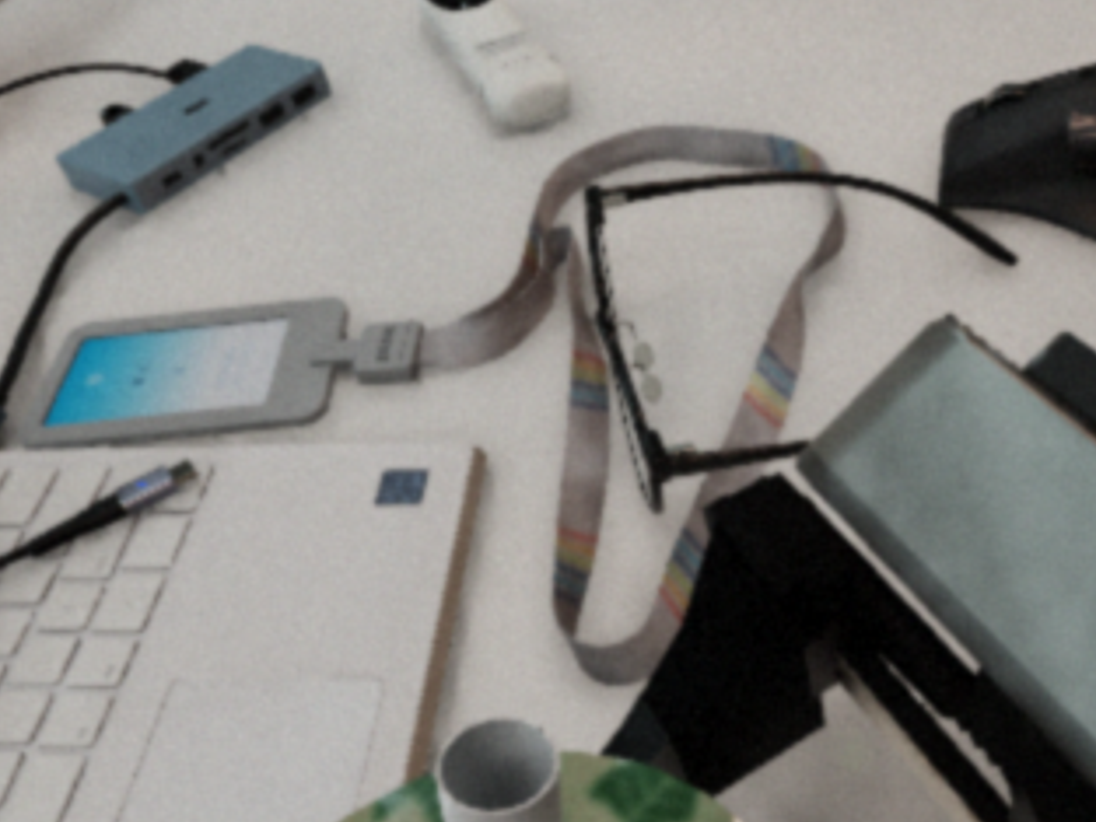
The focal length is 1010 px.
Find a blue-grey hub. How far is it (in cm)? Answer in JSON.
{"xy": [246, 85], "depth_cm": 50.1}
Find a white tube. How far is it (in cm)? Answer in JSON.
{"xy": [505, 799], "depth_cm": 10.5}
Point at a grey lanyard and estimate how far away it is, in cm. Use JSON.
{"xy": [274, 344], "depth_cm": 38.9}
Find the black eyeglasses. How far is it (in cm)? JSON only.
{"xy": [649, 442], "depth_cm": 27.6}
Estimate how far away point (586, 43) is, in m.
0.54
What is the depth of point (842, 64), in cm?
49.7
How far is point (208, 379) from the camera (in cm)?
37.9
